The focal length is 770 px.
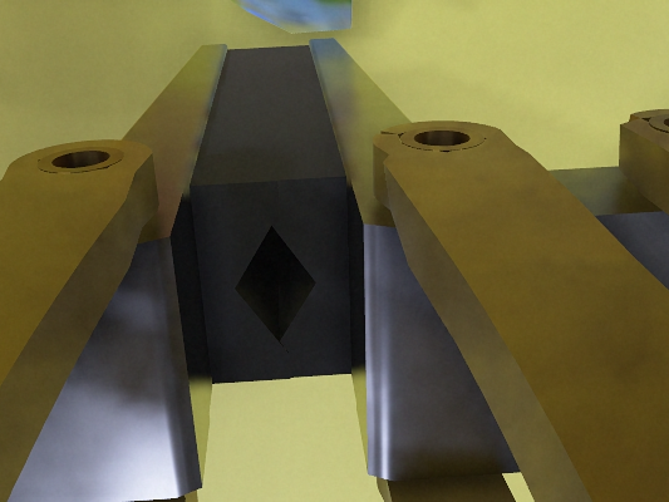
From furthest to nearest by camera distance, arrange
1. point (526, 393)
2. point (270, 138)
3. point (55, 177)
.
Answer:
point (270, 138) > point (55, 177) > point (526, 393)

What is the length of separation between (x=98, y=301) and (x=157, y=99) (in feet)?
0.180

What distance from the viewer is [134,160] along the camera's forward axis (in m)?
0.054

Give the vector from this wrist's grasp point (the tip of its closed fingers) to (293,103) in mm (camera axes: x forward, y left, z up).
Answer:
(-38, -6, -6)

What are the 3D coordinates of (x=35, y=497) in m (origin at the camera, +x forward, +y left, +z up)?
(0.060, 0.023, -0.019)

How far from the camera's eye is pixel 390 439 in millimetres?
61

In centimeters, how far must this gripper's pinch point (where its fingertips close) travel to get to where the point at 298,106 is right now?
4.0

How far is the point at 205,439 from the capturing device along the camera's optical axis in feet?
0.215

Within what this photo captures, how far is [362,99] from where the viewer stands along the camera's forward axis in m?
0.088

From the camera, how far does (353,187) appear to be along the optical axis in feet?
0.199

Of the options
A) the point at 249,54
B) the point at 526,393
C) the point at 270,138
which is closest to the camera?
the point at 526,393

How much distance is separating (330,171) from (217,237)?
11 mm

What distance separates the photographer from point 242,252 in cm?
6.8

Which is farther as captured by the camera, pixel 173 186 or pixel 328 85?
pixel 328 85

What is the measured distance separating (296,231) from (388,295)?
0.050 ft

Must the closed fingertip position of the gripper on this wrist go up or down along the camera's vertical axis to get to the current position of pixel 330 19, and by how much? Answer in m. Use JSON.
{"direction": "up", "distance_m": 0.020}

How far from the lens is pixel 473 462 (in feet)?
0.203

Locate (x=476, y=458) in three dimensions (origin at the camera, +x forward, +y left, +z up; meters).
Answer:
(0.062, -0.011, -0.016)

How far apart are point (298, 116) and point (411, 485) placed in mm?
42

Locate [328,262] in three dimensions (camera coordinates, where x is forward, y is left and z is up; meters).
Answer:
(0.070, 0.001, -0.001)

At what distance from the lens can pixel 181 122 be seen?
8.1 centimetres

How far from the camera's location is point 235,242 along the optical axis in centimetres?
6.8

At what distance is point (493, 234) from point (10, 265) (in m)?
0.024

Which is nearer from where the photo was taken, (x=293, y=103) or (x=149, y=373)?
(x=149, y=373)

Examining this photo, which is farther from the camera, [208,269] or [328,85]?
[328,85]
